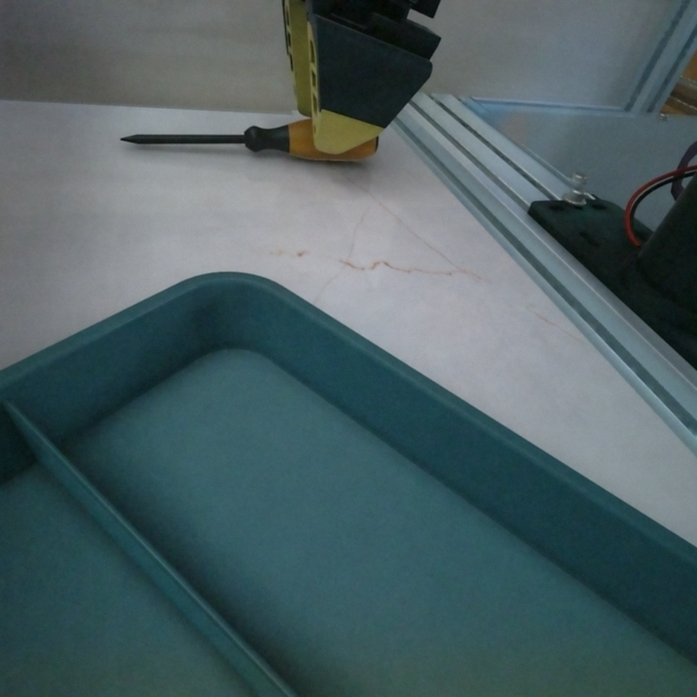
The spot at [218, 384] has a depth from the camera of 15.3 cm.
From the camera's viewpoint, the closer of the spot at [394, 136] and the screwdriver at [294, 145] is the screwdriver at [294, 145].
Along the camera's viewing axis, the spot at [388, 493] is 13.4 cm out.
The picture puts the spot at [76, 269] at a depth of 18.6 cm.
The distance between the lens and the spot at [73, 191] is 22.5 cm.
